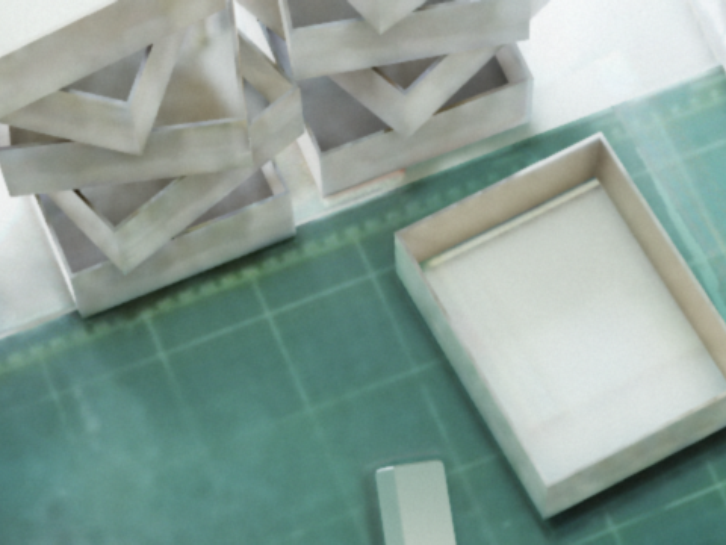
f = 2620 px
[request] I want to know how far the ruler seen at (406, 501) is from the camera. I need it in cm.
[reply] 112.0 cm
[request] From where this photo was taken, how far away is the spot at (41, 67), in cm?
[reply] 101.2 cm
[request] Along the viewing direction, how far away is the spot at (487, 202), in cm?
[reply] 115.0 cm
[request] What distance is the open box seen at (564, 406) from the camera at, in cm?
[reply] 113.7 cm
